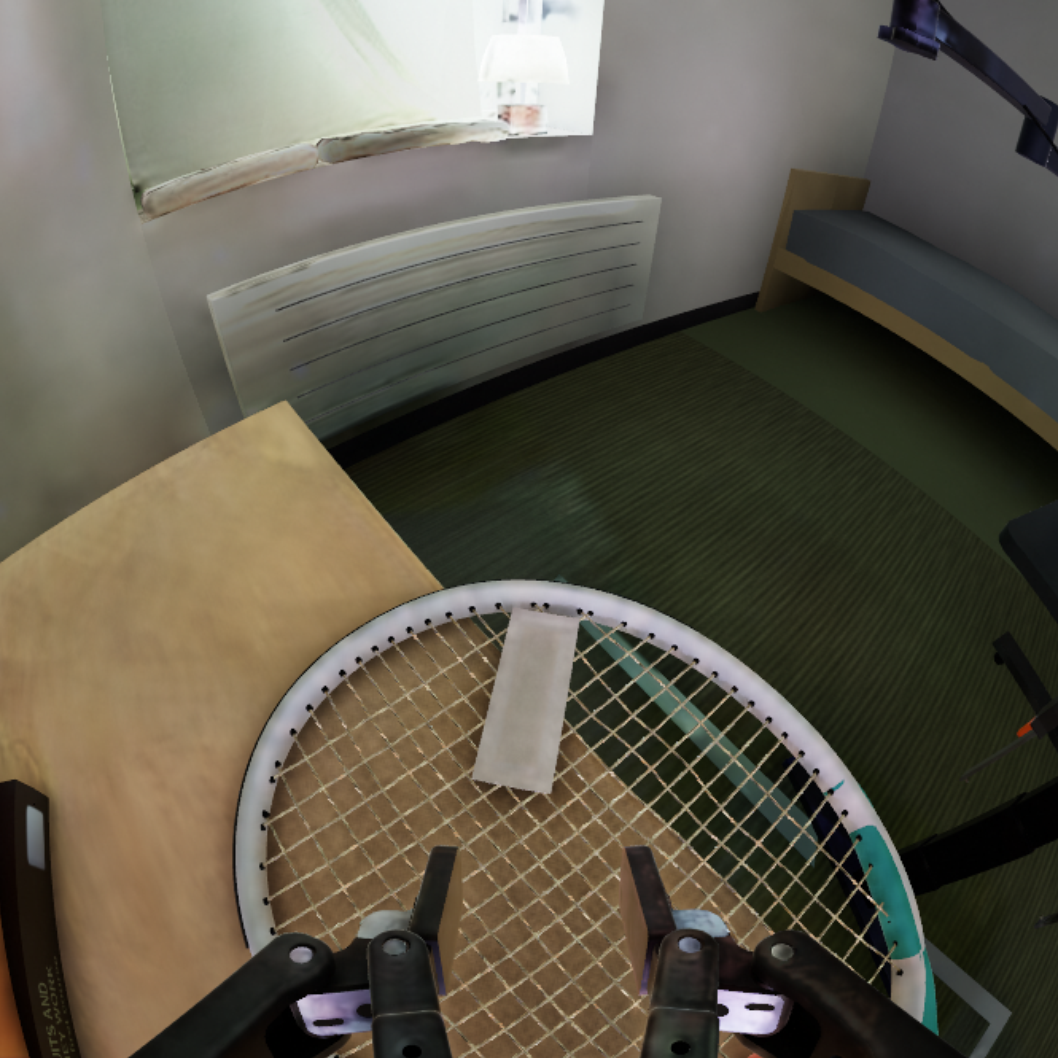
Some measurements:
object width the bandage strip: 0.036 meters
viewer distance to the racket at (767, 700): 0.254 meters
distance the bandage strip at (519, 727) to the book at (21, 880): 0.273 meters
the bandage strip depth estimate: 0.250 meters
